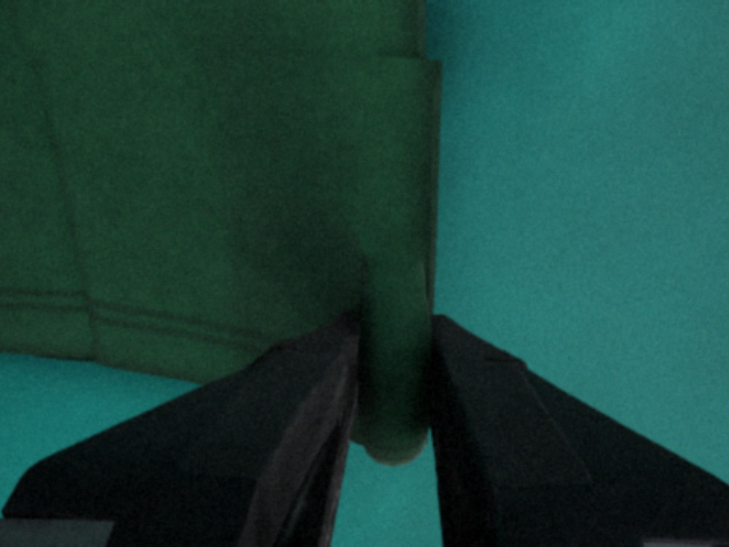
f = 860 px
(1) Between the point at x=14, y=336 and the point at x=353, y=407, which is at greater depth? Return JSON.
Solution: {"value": "point at x=14, y=336"}
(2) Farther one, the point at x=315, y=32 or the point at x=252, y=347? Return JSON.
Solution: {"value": "point at x=252, y=347"}
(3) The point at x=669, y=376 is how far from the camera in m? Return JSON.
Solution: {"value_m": 0.206}
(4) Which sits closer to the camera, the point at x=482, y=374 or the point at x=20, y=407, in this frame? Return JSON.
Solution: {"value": "point at x=482, y=374"}
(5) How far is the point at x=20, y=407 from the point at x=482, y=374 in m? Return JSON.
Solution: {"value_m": 0.149}
